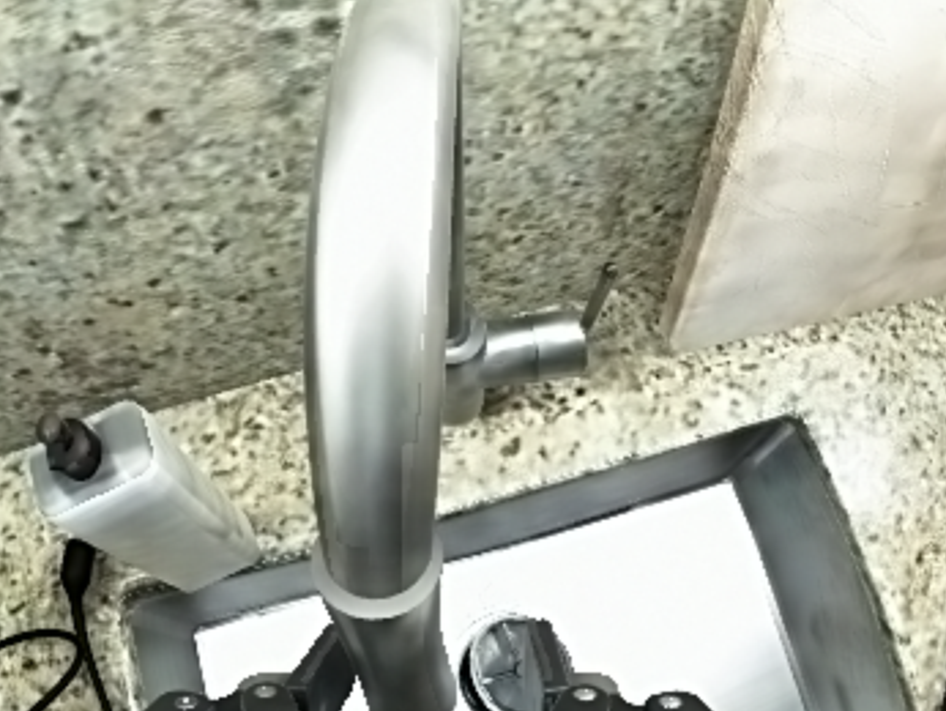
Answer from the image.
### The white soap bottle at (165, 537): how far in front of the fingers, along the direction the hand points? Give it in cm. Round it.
13 cm

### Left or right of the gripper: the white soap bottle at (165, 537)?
left

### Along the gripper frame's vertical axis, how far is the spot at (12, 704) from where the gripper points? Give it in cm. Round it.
down 16 cm

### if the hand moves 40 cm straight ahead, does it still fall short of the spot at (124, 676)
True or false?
false

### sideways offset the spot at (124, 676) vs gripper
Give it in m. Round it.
left 0.22 m

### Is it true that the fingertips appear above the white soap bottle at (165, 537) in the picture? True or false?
false

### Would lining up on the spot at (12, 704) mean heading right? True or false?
false

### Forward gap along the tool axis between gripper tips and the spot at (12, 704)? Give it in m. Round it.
0.16 m

